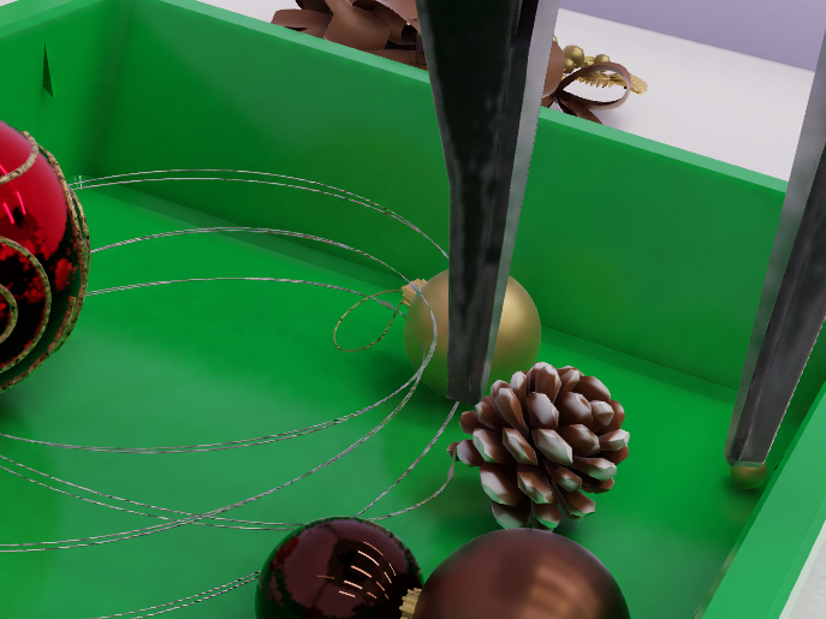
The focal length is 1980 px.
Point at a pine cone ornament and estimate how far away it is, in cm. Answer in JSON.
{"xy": [534, 440], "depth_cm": 41.7}
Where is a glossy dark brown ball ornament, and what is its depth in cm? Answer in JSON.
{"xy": [334, 602], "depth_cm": 34.7}
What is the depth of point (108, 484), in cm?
41.2
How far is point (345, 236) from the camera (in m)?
0.532
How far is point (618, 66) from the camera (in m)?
0.711
